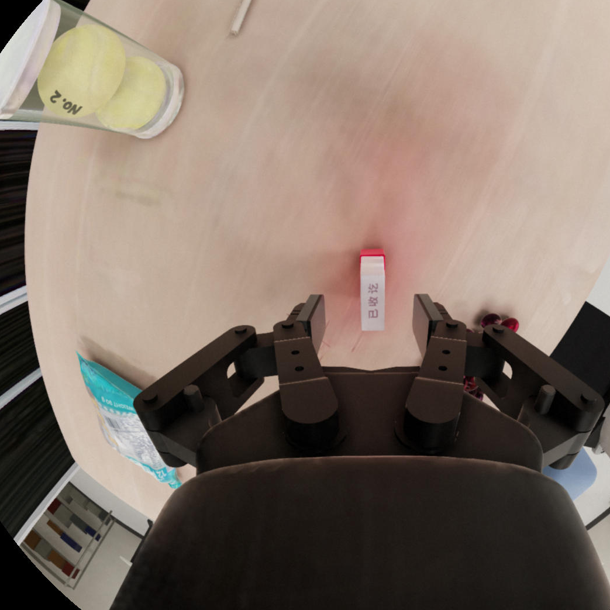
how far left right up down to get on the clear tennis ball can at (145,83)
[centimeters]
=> Left 15.3cm, up 15.5cm
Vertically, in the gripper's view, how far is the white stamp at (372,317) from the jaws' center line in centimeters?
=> Down 0.6cm
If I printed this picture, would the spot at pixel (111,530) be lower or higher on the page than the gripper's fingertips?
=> Lower
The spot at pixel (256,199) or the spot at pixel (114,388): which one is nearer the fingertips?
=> The spot at pixel (256,199)
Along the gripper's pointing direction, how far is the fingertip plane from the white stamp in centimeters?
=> Roughly 0.8cm
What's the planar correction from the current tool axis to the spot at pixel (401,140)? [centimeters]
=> Right 2.3cm, up 10.3cm
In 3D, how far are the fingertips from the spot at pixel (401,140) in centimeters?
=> Roughly 12.8cm
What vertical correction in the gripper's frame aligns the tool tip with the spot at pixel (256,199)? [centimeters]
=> Up 6.0cm
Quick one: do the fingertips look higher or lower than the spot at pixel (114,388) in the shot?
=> Higher
